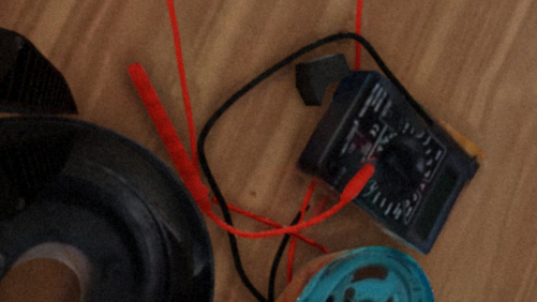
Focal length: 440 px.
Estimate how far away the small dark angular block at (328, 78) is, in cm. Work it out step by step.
True span ≈ 3.5 cm
Edge pixels: (297, 87), (351, 72)
Span in pixels = √((351 − 297)² + (87 − 72)²) = 56 px
Depth = focal length × true span ÷ span in pixels = 440 × 3.5 ÷ 56 = 27.5 cm
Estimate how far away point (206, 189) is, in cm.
24.2
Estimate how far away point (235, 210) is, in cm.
25.6
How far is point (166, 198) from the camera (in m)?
0.216
